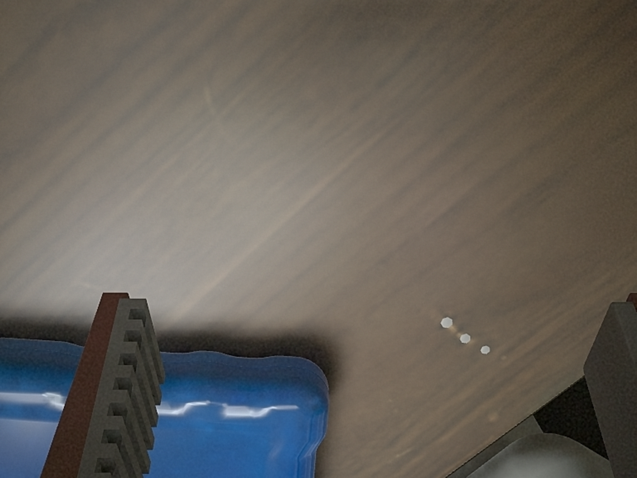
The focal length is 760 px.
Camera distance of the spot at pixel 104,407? 10.0 centimetres
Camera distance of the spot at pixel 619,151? 22.7 centimetres
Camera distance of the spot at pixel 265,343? 25.1 centimetres
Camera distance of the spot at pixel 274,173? 23.0 centimetres
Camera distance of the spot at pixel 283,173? 23.0 centimetres
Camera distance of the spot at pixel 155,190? 23.2 centimetres
